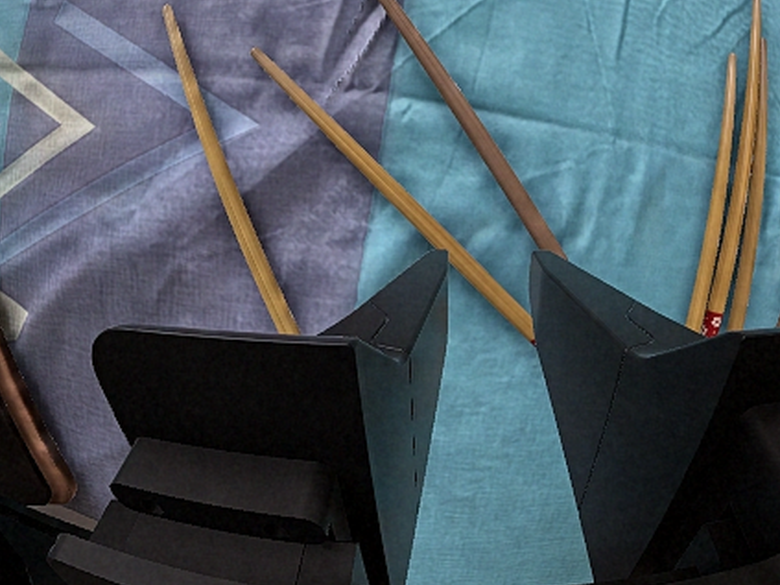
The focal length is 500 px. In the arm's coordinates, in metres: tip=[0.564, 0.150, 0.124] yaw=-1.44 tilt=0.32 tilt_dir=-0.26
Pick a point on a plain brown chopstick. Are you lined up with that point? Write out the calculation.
Plain brown chopstick: pixel (522, 211)
Spot straight below the gripper: (449, 231)
Offset right in the image ~ 0.027 m
Offset up in the image ~ 0.009 m
Image right, in the arm's axes = (cos(yaw), sin(yaw)) = (cos(-1.44), sin(-1.44)) = (0.130, -0.991)
Image up, in the arm's axes = (-sin(yaw), cos(yaw)) = (0.991, 0.130)
Move = offset right * image right + offset up * image up = 0.027 * (0.130, -0.991) + 0.009 * (0.991, 0.130) = (0.012, -0.026) m
New position = tip + move = (0.564, 0.150) + (0.012, -0.026) = (0.576, 0.124) m
Length of the move = sqrt(0.012**2 + (-0.026)**2) = 0.029 m
Lined up (within 0.02 m)? 0.029 >= 0.02, so no
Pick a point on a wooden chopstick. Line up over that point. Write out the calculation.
Wooden chopstick: pixel (242, 220)
Spot straight below the gripper: (449, 231)
Offset right in the image ~ -0.077 m
Offset up in the image ~ 0.006 m
Image right, in the arm's axes = (cos(yaw), sin(yaw)) = (cos(-1.44), sin(-1.44)) = (0.130, -0.991)
Image up, in the arm's axes = (-sin(yaw), cos(yaw)) = (0.991, 0.130)
Move = offset right * image right + offset up * image up = -0.077 * (0.130, -0.991) + 0.006 * (0.991, 0.130) = (-0.004, 0.077) m
New position = tip + move = (0.564, 0.150) + (-0.004, 0.077) = (0.560, 0.227) m
Length of the move = sqrt((-0.004)**2 + 0.077**2) = 0.077 m
Already lined up (within 0.02 m)? 0.077 >= 0.02, so no
